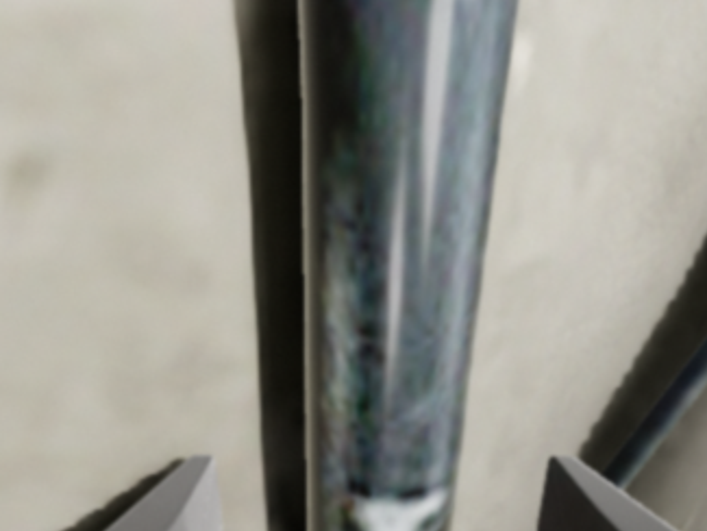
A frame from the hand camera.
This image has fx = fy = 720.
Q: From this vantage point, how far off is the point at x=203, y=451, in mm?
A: 99 millimetres.
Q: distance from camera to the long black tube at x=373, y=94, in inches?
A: 2.7 inches.
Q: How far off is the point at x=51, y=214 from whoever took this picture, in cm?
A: 7.5 centimetres.
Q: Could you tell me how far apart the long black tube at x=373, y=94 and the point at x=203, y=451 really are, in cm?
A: 5.7 centimetres.
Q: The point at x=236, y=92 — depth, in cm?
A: 8.3 centimetres.
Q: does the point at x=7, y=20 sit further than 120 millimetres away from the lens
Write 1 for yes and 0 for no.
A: 0
